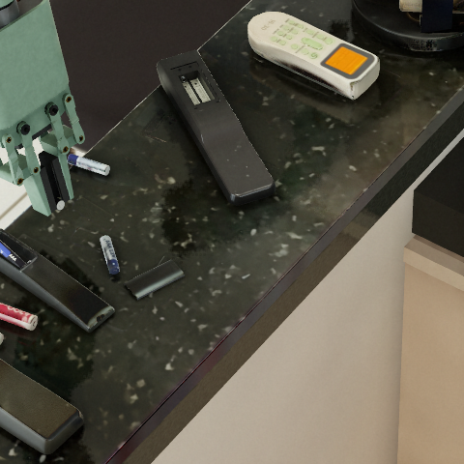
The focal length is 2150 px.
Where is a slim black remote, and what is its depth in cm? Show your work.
Position in the image: (56, 285)
Opposite edges: (35, 295), (55, 265)
Size in the image = √((55 − 35)² + (295 − 265)²) = 36 px
Physical size ≈ 3.5 cm
Distance from the camera = focal length × physical size ÷ size in the image = 2150 × 3.5 ÷ 36 = 209.0 cm
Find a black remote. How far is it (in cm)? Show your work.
Position in the image: (217, 139)
Opposite edges: (194, 140), (235, 116)
Size in the image = √((235 − 194)² + (140 − 116)²) = 48 px
Physical size ≈ 4.8 cm
Distance from the camera = focal length × physical size ÷ size in the image = 2150 × 4.8 ÷ 48 = 215.0 cm
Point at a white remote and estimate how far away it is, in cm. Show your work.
Position in the image: (301, 53)
Opposite edges: (248, 23), (373, 82)
Size in the image = √((373 − 248)² + (82 − 23)²) = 138 px
Physical size ≈ 14.8 cm
Distance from the camera = focal length × physical size ÷ size in the image = 2150 × 14.8 ÷ 138 = 230.6 cm
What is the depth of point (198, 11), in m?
2.909
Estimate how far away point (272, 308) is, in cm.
201.9
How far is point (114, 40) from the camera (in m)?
2.878
